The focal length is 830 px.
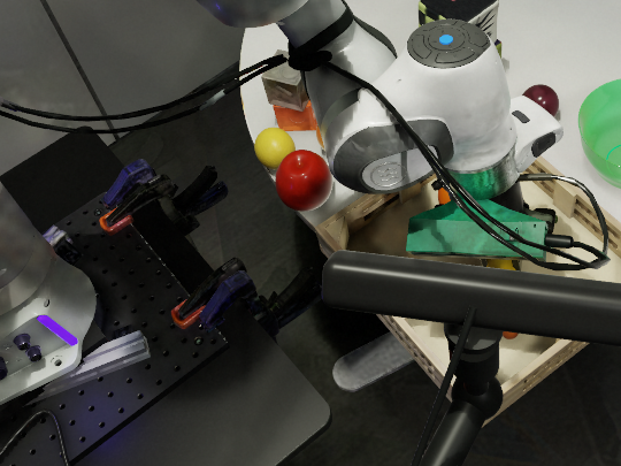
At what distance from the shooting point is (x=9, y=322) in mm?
893

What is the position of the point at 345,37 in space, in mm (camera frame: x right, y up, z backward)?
(34, 186, -781)

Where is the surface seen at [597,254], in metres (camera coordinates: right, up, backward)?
(0.258, -0.019, -0.742)

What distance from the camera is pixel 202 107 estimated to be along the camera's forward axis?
868 millimetres

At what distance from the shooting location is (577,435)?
5.336 feet

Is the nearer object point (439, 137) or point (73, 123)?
point (439, 137)

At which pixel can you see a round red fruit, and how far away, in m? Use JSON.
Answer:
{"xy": [314, 180], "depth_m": 1.052}

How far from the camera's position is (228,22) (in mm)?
612

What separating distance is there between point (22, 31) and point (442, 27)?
4.501 ft

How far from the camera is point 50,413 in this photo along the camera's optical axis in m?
0.953

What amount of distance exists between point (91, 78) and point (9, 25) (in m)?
0.268

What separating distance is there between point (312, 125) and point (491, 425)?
0.809 m

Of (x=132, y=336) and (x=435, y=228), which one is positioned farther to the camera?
(x=132, y=336)

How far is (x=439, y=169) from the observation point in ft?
2.175

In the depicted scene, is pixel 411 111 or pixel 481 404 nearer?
pixel 481 404

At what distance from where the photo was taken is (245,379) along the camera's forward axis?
3.161 feet

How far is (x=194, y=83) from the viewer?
226.5cm

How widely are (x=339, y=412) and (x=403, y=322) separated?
0.837 metres
